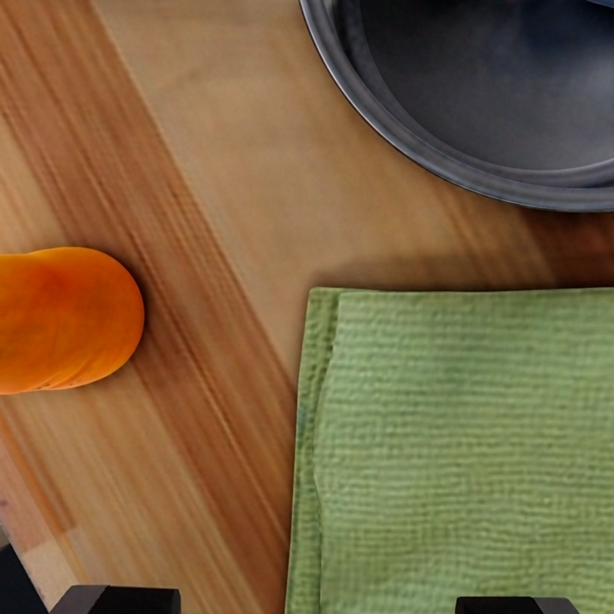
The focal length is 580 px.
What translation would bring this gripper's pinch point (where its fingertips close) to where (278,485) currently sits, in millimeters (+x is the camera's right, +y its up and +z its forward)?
(-8, 7, 46)

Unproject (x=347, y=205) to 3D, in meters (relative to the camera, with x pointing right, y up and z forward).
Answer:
(0.009, 0.022, 0.125)

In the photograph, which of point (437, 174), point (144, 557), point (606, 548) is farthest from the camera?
point (144, 557)

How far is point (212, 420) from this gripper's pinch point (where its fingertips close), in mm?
57

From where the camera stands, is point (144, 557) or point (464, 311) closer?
point (464, 311)

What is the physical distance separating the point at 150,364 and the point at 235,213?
1.54 inches

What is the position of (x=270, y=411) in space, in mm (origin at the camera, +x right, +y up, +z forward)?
(-8, -23, 130)

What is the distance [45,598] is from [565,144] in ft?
0.509

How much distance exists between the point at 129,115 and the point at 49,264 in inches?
1.64

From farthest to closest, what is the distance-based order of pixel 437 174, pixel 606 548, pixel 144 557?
1. pixel 144 557
2. pixel 606 548
3. pixel 437 174

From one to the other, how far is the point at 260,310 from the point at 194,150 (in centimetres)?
3.8

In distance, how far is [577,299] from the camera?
0.370ft

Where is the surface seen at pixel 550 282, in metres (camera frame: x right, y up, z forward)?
(0.051, 0.005, 0.121)

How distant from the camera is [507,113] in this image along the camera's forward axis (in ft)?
0.387

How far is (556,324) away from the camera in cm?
11.3

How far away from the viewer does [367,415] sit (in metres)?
0.118

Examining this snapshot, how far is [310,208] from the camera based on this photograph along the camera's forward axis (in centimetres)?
12.6

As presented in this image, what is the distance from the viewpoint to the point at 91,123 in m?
0.130

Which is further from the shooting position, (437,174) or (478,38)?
(478,38)

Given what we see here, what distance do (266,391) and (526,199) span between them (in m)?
0.068

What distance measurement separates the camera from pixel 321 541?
0.121 meters

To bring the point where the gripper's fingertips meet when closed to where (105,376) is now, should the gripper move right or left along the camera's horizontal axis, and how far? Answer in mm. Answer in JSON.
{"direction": "left", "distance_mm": 48}

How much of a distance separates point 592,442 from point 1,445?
0.131 m

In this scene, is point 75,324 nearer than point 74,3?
Yes

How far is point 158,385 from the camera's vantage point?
5.21 inches

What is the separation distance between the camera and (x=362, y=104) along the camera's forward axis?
0.096 m
